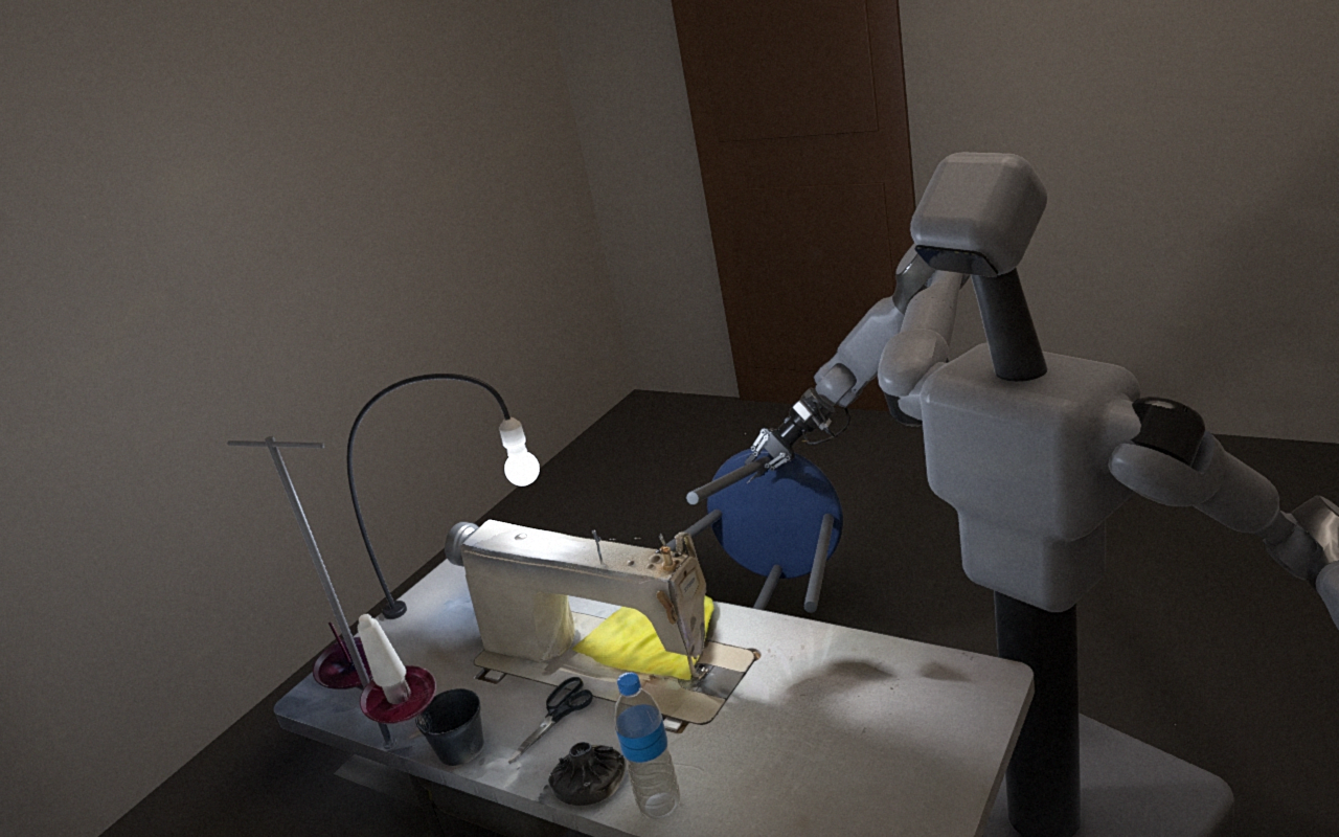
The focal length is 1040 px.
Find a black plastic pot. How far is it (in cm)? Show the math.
Pixel: (459, 718)
Endpoints: (436, 694), (476, 755)
Size in the image = sqrt((476 - 436)**2 + (755 - 694)**2) = 73 px
Actual size ~ 11.6 cm
Depth = focal length * actual size / size in the image = 1040 * 11.6 / 73 = 165.3 cm
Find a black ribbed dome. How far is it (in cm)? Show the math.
Pixel: (574, 787)
Endpoints: (569, 804), (604, 746)
Size in the image = sqrt((604 - 569)**2 + (804 - 746)**2) = 68 px
Actual size ~ 10.1 cm
Depth = focal length * actual size / size in the image = 1040 * 10.1 / 68 = 154.5 cm
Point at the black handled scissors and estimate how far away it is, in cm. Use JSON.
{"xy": [550, 719], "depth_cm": 166.7}
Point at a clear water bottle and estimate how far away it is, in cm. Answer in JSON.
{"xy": [634, 721], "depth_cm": 137.3}
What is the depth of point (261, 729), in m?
3.04
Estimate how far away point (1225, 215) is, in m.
3.19
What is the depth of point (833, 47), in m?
3.54
